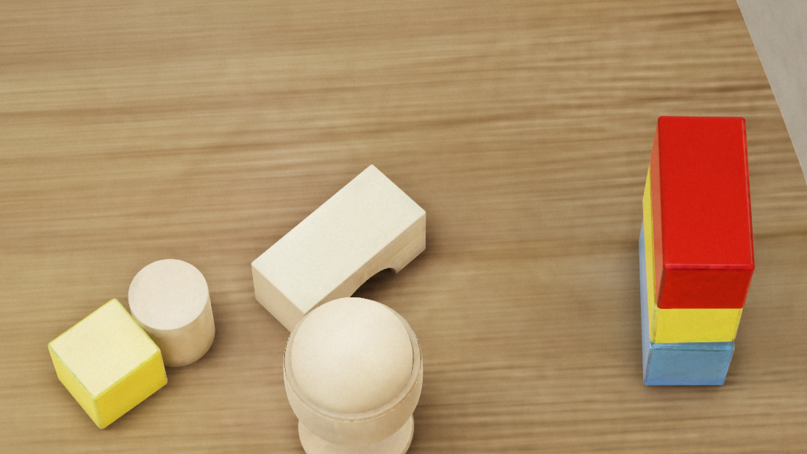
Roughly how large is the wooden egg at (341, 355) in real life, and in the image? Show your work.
True size ~ 4.1 cm
Edges: (291, 355), (412, 355)
Apparent size = 412 - 291 = 121 px
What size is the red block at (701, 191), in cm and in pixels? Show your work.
True size ~ 6.6 cm
Edges: (698, 116), (706, 308)
Apparent size = sqrt((706 - 698)**2 + (308 - 116)**2) = 192 px
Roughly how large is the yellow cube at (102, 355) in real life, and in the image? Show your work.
True size ~ 3.8 cm
Edges: (79, 322), (137, 403)
Apparent size = sqrt((137 - 79)**2 + (403 - 322)**2) = 100 px
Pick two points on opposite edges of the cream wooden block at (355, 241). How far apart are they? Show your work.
True size ~ 6.7 cm
Edges: (270, 312), (409, 197)
Apparent size = sqrt((409 - 270)**2 + (312 - 197)**2) = 180 px
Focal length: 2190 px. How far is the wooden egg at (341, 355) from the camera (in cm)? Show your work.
Depth = focal length * true size / apparent size = 2190 * 4.1 / 121 = 74.2 cm
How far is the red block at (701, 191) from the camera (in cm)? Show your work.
Depth = focal length * true size / apparent size = 2190 * 6.6 / 192 = 75.3 cm
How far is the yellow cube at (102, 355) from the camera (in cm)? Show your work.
Depth = focal length * true size / apparent size = 2190 * 3.8 / 100 = 83.2 cm
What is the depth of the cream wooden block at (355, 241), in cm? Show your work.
Depth = focal length * true size / apparent size = 2190 * 6.7 / 180 = 81.5 cm
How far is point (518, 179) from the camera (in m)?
0.847
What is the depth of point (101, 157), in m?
0.857
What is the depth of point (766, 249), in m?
0.829
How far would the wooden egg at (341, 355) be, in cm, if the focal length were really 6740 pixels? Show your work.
Depth = focal length * true size / apparent size = 6740 * 4.1 / 121 = 228.4 cm
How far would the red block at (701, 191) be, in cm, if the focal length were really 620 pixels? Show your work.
Depth = focal length * true size / apparent size = 620 * 6.6 / 192 = 21.3 cm
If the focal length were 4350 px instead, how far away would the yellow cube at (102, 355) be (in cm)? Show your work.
Depth = focal length * true size / apparent size = 4350 * 3.8 / 100 = 165.3 cm
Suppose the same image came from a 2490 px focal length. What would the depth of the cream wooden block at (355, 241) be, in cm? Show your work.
Depth = focal length * true size / apparent size = 2490 * 6.7 / 180 = 92.7 cm
